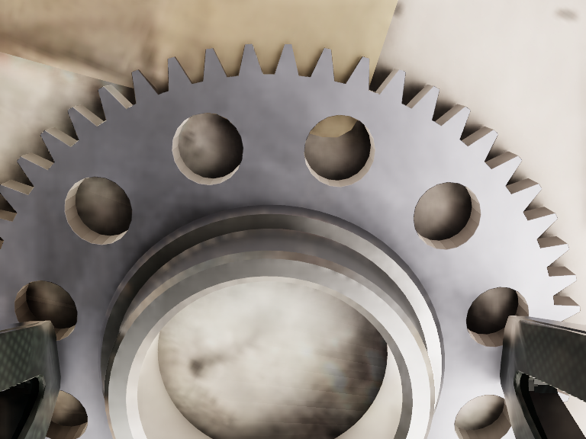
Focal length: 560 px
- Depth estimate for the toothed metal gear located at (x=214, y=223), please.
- I'd estimate 9.7 cm.
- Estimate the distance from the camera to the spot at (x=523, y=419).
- 9.5 cm or so.
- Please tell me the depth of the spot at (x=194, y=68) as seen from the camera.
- Its depth is about 9.5 cm.
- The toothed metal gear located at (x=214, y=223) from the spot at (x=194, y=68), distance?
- Approximately 2.7 cm.
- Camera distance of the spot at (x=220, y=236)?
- The depth is 9.7 cm.
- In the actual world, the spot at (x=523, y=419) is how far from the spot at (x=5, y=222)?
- About 9.7 cm, straight-line.
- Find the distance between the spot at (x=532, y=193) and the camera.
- Roughly 10.1 cm from the viewpoint.
